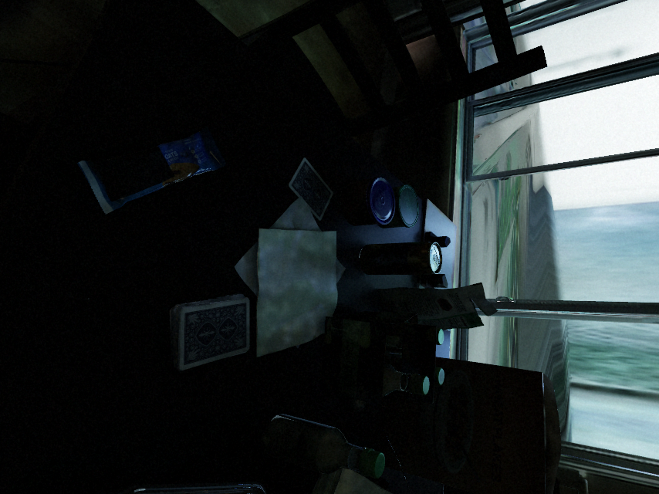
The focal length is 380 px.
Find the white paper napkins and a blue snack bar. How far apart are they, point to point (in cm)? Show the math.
White paper napkins: at (301, 272), depth ≈ 56.5 cm
Blue snack bar: at (187, 162), depth ≈ 42.2 cm
Gap across the image ≈ 17.8 cm
Depth gap = 56.5 - 42.2 = 14.3 cm
Total distance = sqrt(gap across the image^2 + depth gap^2) = sqrt(17.8^2 + 14.3^2) = 22.8 cm
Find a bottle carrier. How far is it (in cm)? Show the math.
Pixel: (350, 357)
Opposite edges: (323, 356), (435, 361)
Size in pixels = sqrt((435 - 323)^2 + (361 - 356)^2) = 112 px
True size ≈ 17.2 cm
Distance = focal length * true size / size in pixels = 380 * 17.2 / 112 = 58.4 cm
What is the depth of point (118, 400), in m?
0.357
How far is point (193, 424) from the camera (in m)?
0.415
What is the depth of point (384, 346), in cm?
54.6
